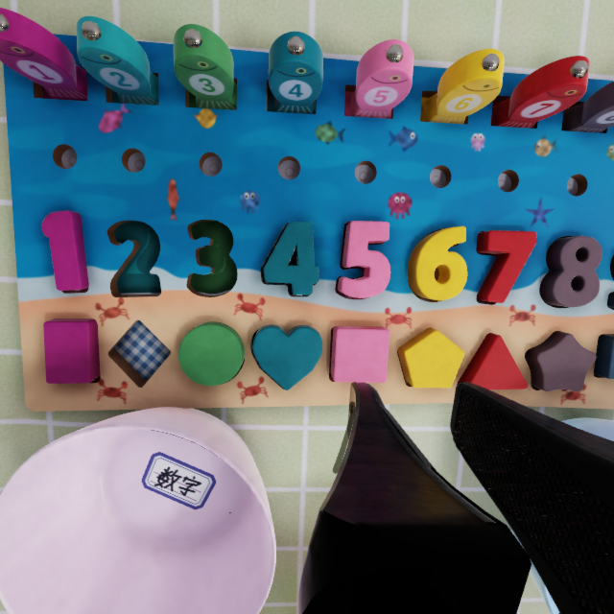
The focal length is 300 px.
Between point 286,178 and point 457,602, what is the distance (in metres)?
0.162

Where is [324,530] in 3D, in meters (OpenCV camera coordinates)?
(0.002, 0.028, 0.037)

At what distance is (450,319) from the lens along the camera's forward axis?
164 mm

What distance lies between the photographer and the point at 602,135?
0.157m

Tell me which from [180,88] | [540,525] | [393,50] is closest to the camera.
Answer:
[540,525]

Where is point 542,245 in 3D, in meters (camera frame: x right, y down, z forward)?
(0.127, -0.033, 0.162)

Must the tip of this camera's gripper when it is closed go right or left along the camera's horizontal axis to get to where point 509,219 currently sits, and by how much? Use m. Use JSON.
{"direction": "right", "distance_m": 0.071}

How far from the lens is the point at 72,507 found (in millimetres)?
157

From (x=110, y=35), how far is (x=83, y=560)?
241mm

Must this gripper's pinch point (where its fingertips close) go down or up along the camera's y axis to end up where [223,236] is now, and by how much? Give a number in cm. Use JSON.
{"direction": "up", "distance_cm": 7.2}

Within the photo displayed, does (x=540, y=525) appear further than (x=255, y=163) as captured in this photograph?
No

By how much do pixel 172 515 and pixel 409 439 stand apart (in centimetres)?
17.4

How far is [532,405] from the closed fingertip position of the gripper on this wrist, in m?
0.114

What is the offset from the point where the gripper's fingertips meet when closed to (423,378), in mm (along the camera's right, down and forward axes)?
(25, 3, 52)

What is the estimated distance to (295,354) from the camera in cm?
15.5

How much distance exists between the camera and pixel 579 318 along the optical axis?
16.7cm

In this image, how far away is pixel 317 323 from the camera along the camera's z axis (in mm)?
161

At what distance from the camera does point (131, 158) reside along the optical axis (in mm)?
153

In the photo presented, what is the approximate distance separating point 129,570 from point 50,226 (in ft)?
0.606

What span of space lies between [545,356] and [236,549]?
200mm

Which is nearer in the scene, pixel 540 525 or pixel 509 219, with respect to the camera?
pixel 540 525

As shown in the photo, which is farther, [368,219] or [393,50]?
[368,219]

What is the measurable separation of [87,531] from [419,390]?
0.640 ft

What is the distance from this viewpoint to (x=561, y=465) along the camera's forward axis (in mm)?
67

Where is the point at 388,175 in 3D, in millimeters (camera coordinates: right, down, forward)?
(42, -68, 154)

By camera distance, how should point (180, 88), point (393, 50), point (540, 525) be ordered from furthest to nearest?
point (180, 88), point (393, 50), point (540, 525)

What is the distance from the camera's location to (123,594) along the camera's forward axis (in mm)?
155
